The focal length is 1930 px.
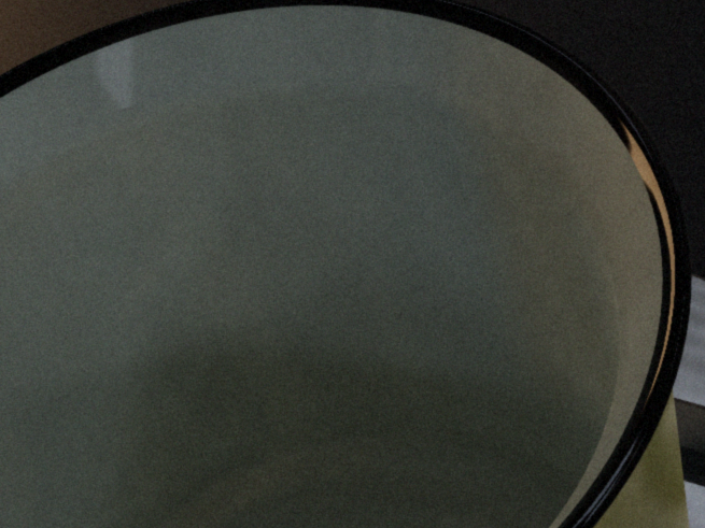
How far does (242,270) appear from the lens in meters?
0.240

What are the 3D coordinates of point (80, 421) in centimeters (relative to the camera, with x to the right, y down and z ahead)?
(-3.4, 2.0, 24.2)

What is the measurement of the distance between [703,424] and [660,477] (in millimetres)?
96

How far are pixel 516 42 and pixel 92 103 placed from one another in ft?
0.164

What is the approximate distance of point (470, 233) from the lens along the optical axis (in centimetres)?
22.5

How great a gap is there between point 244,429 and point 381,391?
0.77 inches

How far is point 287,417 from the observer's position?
260 mm

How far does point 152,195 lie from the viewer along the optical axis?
0.229 meters

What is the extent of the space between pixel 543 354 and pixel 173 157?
0.163 feet

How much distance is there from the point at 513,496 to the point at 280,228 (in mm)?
51

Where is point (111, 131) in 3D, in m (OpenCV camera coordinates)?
(-0.028, -0.015, 0.221)

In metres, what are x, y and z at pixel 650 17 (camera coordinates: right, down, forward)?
(0.055, -0.045, 0.361)

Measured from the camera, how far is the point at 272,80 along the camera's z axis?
219 mm

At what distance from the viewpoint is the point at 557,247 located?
21.1cm

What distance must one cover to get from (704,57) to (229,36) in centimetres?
15.3

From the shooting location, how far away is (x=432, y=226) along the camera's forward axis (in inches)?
8.99

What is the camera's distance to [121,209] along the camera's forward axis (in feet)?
0.750

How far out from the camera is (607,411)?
0.727 ft
